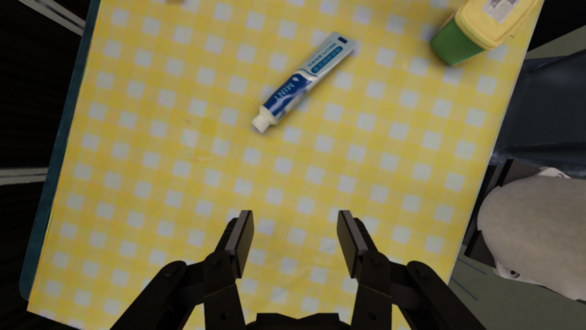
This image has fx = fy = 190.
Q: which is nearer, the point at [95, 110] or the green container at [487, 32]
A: The green container at [487, 32].
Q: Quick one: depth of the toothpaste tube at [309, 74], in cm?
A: 28.0 centimeters.
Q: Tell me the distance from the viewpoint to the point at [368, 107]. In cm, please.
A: 30.4 centimeters.
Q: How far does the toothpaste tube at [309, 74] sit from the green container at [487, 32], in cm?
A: 22.4 centimeters.
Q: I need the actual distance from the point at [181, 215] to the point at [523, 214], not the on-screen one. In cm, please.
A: 50.8 centimeters.
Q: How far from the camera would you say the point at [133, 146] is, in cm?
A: 31.9 centimeters.
